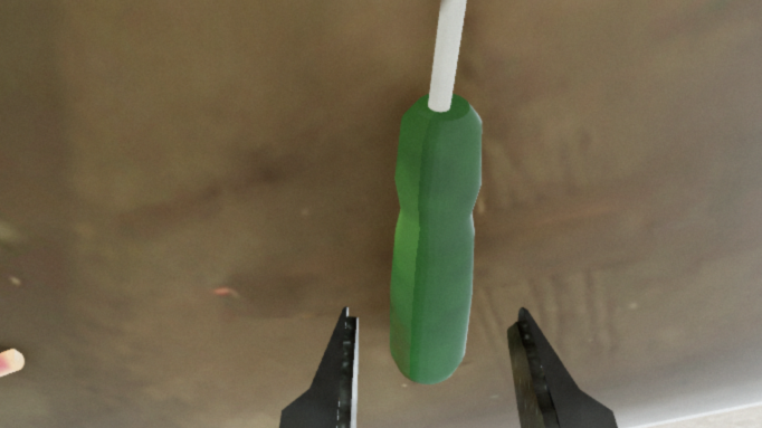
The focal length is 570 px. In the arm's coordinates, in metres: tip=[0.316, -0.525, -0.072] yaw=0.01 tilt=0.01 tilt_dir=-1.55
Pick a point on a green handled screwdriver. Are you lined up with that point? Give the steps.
Green handled screwdriver: pixel (434, 321)
Going straight down, the gripper lands at: (431, 283)
Error right in the picture ≈ 0.001 m
Error up in the picture ≈ -0.015 m
Picture right, in the arm's axes = (cos(yaw), sin(yaw)) = (cos(0.01), sin(0.01)) = (1.000, 0.010)
Picture up, in the arm's axes = (-sin(yaw), cos(yaw)) = (-0.010, 1.000)
Move = error right × picture right + error up × picture up = 0.001 × (1.000, 0.010) + (-0.015) × (-0.010, 1.000) = (0.001, -0.015) m
Target = tip + move = (0.316, -0.525) + (0.001, -0.015) = (0.317, -0.540) m
Length of the move = √(0.001² + (-0.015)²) = 0.015 m
Lined up (within 0.02 m)? 0.015 < 0.02, so yes
